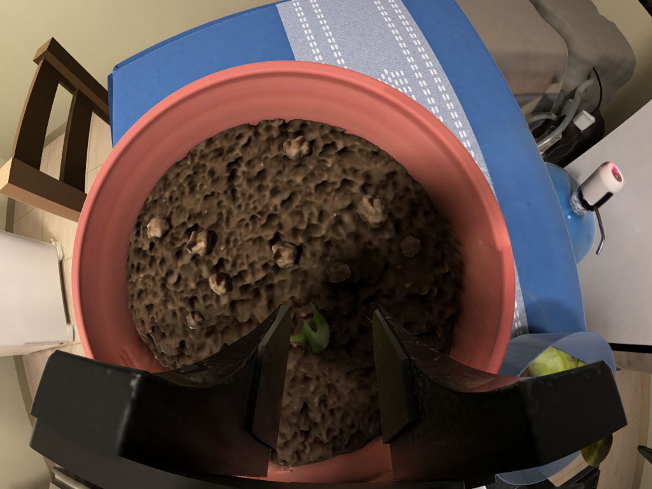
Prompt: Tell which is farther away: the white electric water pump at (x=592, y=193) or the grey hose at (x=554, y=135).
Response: the grey hose

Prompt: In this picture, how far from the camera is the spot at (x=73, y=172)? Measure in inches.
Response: ~20.1in

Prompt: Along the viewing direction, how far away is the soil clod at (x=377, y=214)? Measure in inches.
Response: ~8.0in

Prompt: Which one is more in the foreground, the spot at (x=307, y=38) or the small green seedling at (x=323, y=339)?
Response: the small green seedling at (x=323, y=339)

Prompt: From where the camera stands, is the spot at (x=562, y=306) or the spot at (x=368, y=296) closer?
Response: the spot at (x=368, y=296)

